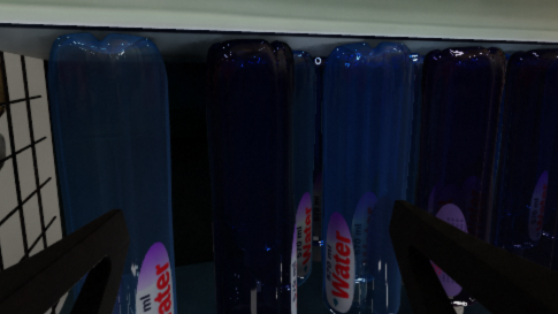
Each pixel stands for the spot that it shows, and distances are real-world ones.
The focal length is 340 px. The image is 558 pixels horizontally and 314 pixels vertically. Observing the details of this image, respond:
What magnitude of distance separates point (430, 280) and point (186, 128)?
0.387 meters

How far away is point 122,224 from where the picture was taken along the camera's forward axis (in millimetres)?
111

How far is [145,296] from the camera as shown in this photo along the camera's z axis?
205 mm

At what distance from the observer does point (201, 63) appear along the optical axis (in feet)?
1.425

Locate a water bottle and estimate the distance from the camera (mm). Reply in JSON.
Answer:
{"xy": [456, 171], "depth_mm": 270}

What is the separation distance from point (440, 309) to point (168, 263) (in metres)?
0.168

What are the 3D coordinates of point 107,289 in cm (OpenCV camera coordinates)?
(-5.0, 3.8, 10.0)

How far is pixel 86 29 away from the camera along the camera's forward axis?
0.549 feet

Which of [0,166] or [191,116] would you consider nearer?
[0,166]

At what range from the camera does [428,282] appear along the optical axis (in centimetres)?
10.3

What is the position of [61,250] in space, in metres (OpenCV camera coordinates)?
(-0.051, 0.022, 0.081)

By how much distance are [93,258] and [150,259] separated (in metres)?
0.119

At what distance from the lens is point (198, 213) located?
18.64 inches

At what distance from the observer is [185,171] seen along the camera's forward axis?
45.6 cm

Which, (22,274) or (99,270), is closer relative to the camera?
(22,274)

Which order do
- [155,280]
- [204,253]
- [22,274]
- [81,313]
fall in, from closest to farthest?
[22,274] < [81,313] < [155,280] < [204,253]

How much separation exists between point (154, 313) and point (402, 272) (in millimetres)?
162

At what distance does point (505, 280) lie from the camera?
0.068 m
